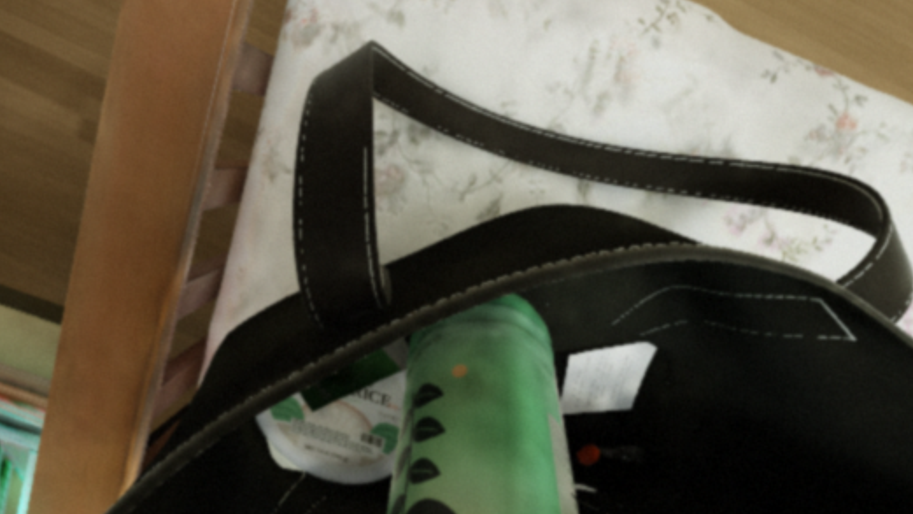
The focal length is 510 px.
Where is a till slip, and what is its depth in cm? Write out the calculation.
Pixel: (608, 381)
Edge pixels: (564, 381), (644, 375)
Size in the image = √((644 - 564)² + (381 - 375)²) = 80 px
Physical size ≈ 7.1 cm
Distance = focal length · physical size / size in the image = 510 · 7.1 / 80 = 45.3 cm
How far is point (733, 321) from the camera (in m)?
0.295
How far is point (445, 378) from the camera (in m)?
0.186
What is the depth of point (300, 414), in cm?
39.3
